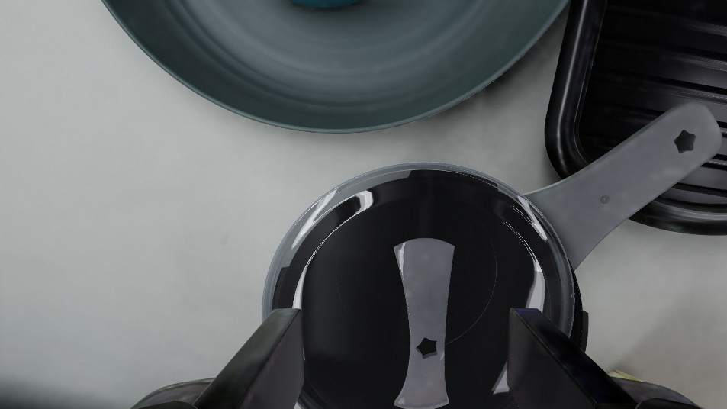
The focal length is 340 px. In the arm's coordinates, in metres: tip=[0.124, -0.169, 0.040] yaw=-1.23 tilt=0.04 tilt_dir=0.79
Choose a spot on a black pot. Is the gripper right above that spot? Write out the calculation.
Black pot: pixel (576, 214)
Where the gripper would land: (402, 305)
Gap right in the picture ≈ 0.065 m
Gap up in the picture ≈ 0.029 m
Picture right, in the arm's axes = (cos(yaw), sin(yaw)) = (cos(-1.23), sin(-1.23)) = (0.334, -0.942)
Picture up, in the arm's axes = (-sin(yaw), cos(yaw)) = (0.942, 0.334)
Move = gap right · picture right + gap up · picture up = 0.065 · (0.334, -0.942) + 0.029 · (0.942, 0.334) = (0.049, -0.052) m
Goal = tip + move = (0.124, -0.169) + (0.049, -0.052) = (0.173, -0.221) m
Distance to move = √(0.049² + (-0.052)²) = 0.071 m
Lined up (within 0.02 m)? 0.071 ≥ 0.02, so no
